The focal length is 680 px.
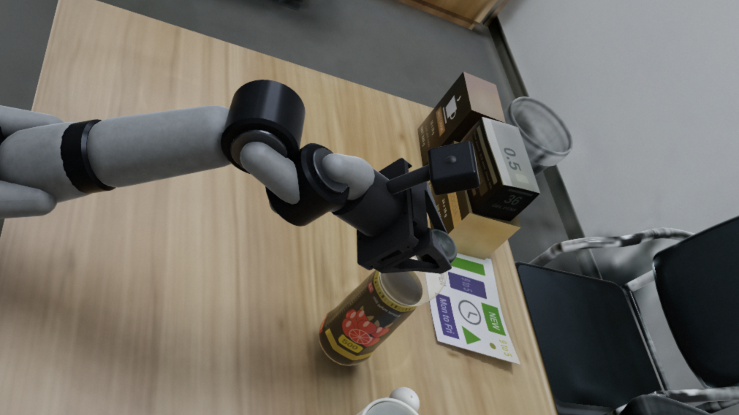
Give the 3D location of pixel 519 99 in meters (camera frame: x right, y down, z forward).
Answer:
(0.552, -0.397, 2.522)

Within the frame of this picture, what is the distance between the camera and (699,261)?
5.925ft

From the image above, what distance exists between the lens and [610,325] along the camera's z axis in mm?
1870

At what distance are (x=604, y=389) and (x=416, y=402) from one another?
1095 mm

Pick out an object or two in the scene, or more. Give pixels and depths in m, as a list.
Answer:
- black box (494, 149): 1.015 m
- printed paper sheet (475, 322): 1.022 m

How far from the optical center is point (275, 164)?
0.546 metres

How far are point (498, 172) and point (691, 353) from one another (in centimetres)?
106.2

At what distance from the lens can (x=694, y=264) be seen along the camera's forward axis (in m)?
1.811

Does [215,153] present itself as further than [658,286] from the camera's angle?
No

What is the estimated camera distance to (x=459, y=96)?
44.89 inches

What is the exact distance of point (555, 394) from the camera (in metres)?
1.614

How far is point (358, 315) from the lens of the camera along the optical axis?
78.1 cm

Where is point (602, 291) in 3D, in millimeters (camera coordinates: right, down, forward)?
(663, 238, 1946)

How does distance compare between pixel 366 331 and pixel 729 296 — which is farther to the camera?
pixel 729 296

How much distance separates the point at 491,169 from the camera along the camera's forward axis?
3.295 ft

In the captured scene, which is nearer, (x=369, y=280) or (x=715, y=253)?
(x=369, y=280)

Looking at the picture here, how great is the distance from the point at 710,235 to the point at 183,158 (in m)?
1.628

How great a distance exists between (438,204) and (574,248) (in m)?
0.839
